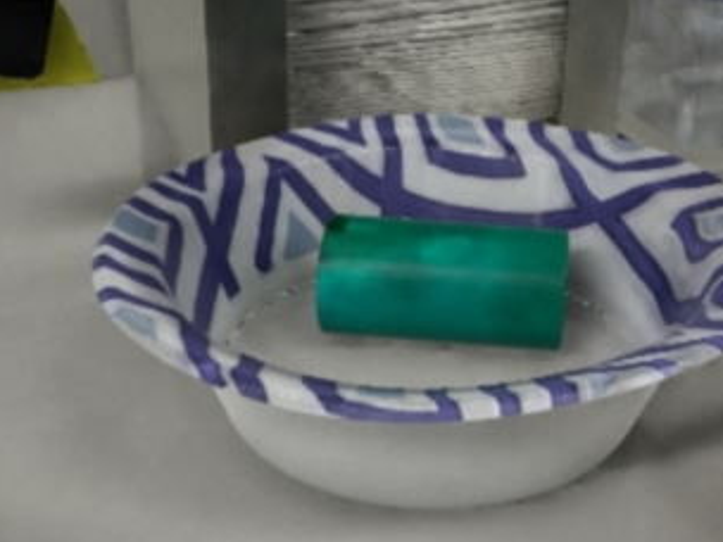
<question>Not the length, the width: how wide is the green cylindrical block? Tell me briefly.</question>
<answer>Somewhere near 2.9 cm.</answer>
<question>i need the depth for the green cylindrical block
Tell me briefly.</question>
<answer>26.2 cm.</answer>
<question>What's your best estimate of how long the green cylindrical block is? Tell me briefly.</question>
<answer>Maybe 5.9 cm.</answer>
